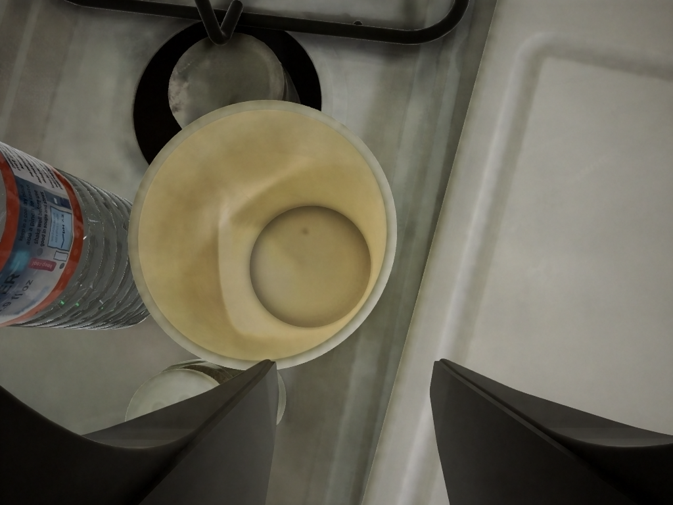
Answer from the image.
depth to the black stove grate seen at 158,9 (inches): 12.3
sensor-to-paper cup seen at 231,274 distance (inches): 10.7
greater camera distance (point 496,362, point 309,18): point 309,18
more remote of point 668,138 and point 319,471: point 319,471
estimated depth of point 334,162 (inches): 8.9
depth reading for point 614,390 (inches): 8.4
real distance the black stove grate seen at 158,9 to point 309,18 (inches): 3.1
point 242,241 distance to camera (inches): 11.1
